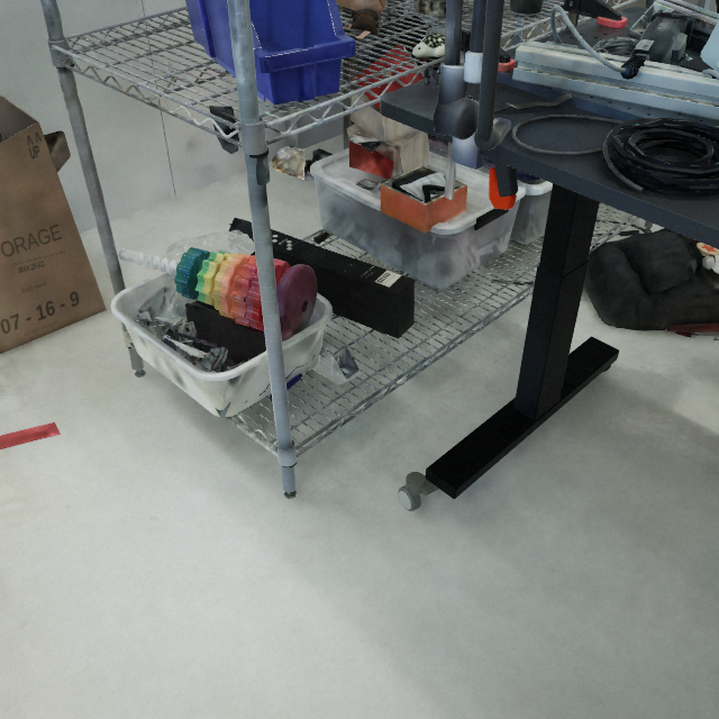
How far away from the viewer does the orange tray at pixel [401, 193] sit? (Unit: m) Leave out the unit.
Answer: 1.6
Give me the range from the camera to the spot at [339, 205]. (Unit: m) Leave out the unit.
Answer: 1.9
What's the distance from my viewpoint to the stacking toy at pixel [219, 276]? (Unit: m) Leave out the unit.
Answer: 1.4
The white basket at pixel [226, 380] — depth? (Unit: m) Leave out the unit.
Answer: 1.4
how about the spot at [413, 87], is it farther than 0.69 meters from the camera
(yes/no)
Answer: yes
